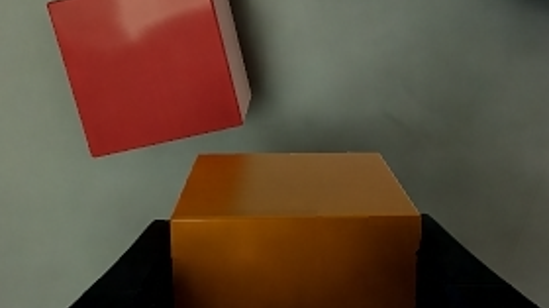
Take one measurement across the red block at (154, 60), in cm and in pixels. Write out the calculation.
Real span ≈ 4.6 cm
Edge pixels: (70, 82), (236, 40)
Span in pixels = √((236 - 70)² + (82 - 40)²) = 171 px
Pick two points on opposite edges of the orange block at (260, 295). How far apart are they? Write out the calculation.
Real span ≈ 3.9 cm
Edge pixels: (172, 295), (415, 295)
Span in pixels = 415 - 172 = 243 px
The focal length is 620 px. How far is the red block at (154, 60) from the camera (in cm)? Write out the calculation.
Depth = focal length · real span / span in pixels = 620 · 4.6 / 171 = 16.7 cm
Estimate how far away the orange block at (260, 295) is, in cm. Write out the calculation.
Depth = focal length · real span / span in pixels = 620 · 3.9 / 243 = 10.0 cm
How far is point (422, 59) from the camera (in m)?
0.188
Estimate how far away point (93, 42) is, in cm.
15.2
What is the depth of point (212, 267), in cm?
10.0
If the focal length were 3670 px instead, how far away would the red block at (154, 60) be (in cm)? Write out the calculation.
Depth = focal length · real span / span in pixels = 3670 · 4.6 / 171 = 98.7 cm
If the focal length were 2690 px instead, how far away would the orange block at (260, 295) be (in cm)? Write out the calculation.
Depth = focal length · real span / span in pixels = 2690 · 3.9 / 243 = 43.2 cm
